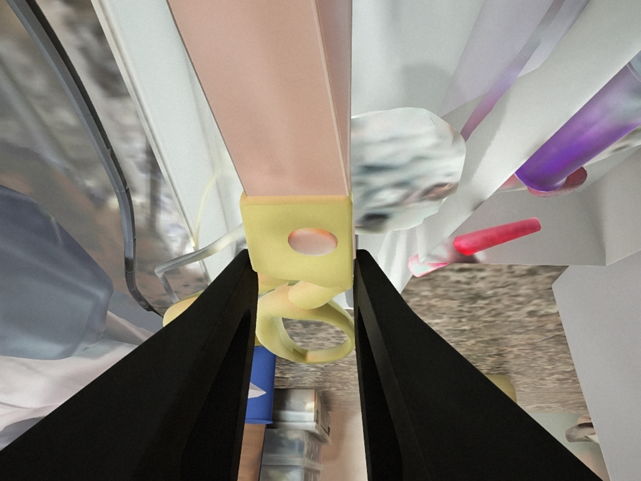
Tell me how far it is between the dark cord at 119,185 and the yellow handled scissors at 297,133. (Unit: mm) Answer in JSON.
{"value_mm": 87}
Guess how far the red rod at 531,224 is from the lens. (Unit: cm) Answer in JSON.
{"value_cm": 12.4}
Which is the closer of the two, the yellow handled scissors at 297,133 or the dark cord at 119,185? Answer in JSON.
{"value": "yellow handled scissors"}
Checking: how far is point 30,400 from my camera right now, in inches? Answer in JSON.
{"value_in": 7.8}
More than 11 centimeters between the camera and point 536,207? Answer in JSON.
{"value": true}
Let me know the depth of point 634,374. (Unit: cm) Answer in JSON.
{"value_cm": 16.5}
